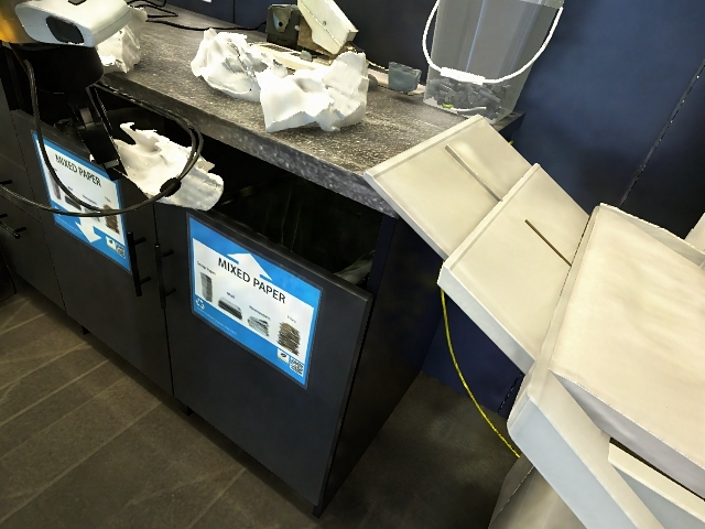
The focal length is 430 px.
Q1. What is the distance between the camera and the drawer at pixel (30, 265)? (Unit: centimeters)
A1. 125.8 cm

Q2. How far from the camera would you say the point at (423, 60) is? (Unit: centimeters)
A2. 102.3 cm

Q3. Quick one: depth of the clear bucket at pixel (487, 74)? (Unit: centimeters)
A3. 75.0 cm

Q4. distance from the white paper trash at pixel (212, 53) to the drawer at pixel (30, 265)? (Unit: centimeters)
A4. 101.4 cm

